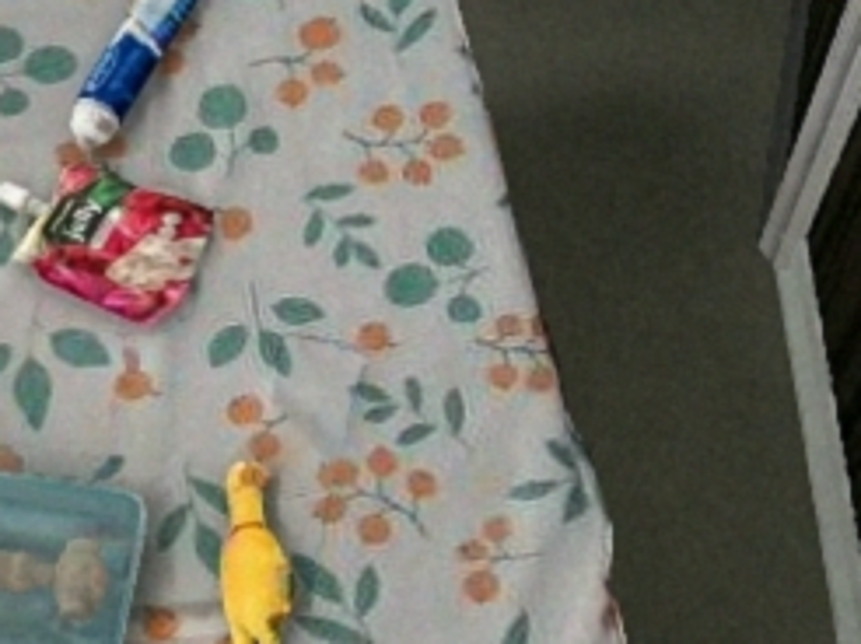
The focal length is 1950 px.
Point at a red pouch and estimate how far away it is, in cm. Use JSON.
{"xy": [124, 225], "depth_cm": 131.9}
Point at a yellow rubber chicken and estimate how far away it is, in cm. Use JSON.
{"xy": [257, 551], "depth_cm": 123.2}
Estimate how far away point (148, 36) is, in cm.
136.3
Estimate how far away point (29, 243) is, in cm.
132.8
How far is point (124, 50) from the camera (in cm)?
135.6
